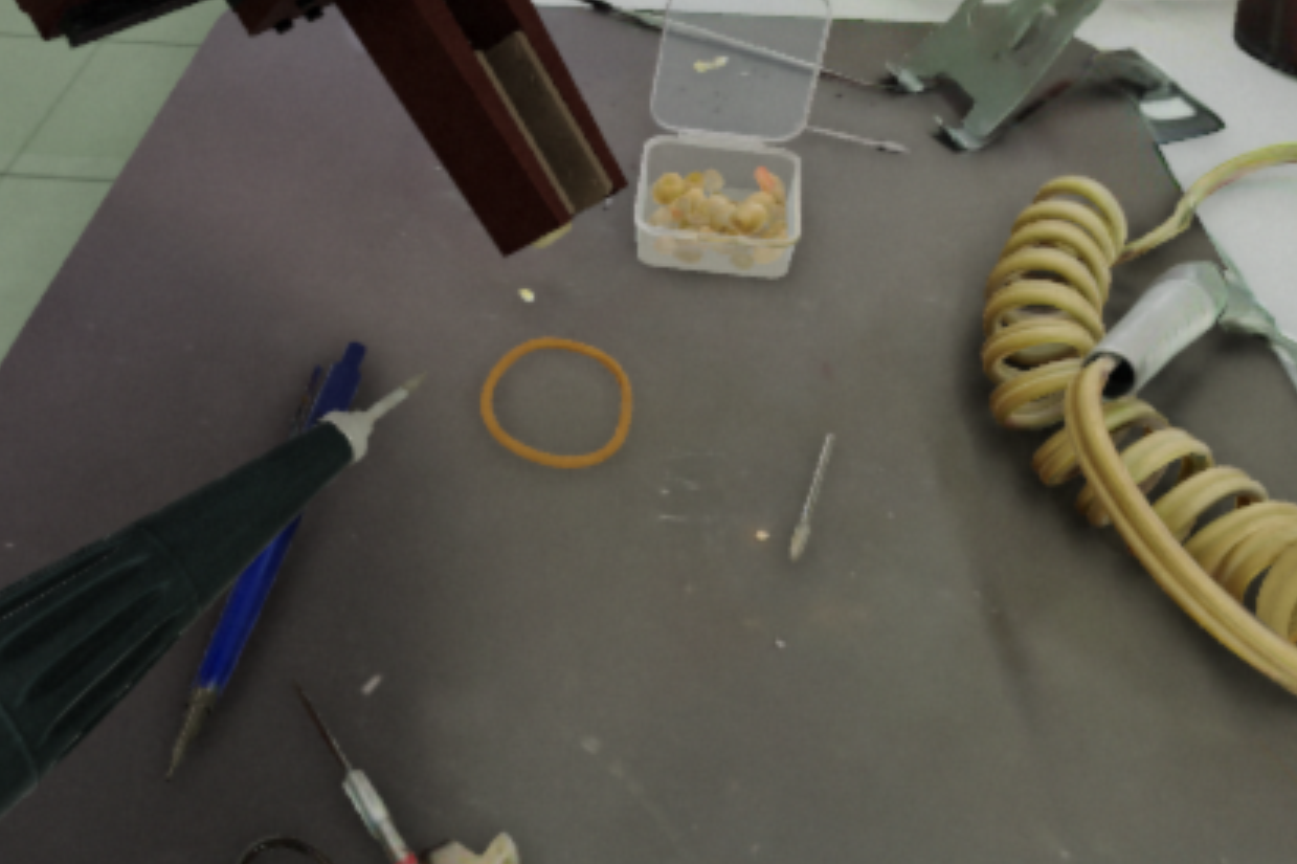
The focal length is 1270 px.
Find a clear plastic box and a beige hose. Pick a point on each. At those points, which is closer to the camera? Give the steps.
Clear plastic box: at (752, 98), depth: about 44.6 cm
Beige hose: at (1113, 485), depth: about 27.9 cm
Comparison: 27.9 < 44.6
Closer: beige hose
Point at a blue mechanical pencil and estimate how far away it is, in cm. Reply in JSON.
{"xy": [202, 702], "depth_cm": 28.5}
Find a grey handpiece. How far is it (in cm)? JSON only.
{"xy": [1194, 303], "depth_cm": 37.2}
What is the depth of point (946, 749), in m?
0.287
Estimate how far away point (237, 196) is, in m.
0.450
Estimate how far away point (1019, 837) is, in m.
0.272
